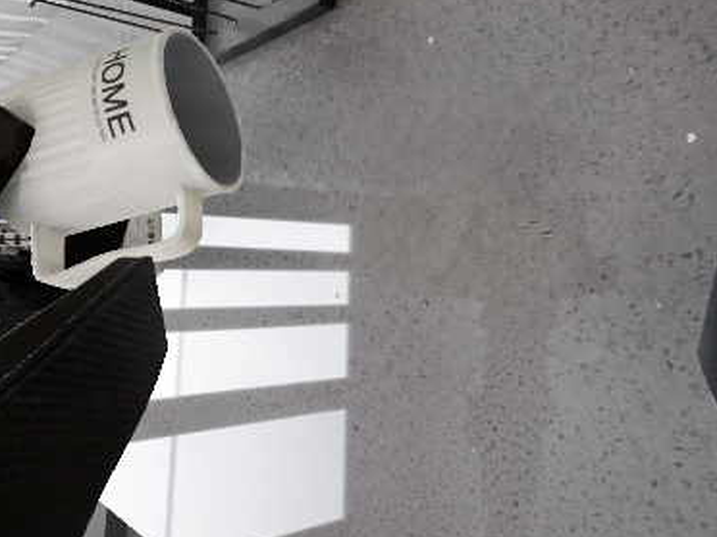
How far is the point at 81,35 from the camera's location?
99.1 cm

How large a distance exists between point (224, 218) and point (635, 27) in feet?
1.318

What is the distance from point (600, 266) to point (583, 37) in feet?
0.365

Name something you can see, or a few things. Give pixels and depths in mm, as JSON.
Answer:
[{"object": "white mug", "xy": [141, 108], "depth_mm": 283}]

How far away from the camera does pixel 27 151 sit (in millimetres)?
296

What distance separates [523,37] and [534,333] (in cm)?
15.3

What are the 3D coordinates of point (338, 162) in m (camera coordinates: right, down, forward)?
(-0.013, -0.075, 0.464)

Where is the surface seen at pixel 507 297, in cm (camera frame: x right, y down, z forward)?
(7.8, 1.4, 34.2)

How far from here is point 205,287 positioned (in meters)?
0.619

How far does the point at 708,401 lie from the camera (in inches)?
10.29

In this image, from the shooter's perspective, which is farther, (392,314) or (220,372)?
(220,372)

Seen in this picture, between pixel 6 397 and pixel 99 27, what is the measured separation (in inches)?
37.96

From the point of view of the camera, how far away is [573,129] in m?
0.309

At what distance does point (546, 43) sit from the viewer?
0.321 meters

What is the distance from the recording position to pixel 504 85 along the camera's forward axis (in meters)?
0.344

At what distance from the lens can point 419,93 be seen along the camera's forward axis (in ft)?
1.307
